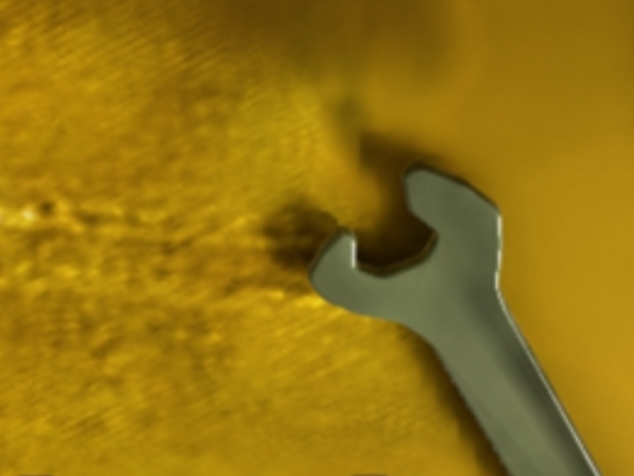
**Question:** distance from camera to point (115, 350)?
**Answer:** Approx. 0.216 m.

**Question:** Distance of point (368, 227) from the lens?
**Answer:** Approx. 0.207 m.

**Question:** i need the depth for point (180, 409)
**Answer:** Approx. 0.220 m.

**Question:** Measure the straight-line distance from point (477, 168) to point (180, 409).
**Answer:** Approx. 0.056 m.

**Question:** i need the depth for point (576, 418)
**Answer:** Approx. 0.220 m.

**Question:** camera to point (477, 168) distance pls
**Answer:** Approx. 0.203 m.

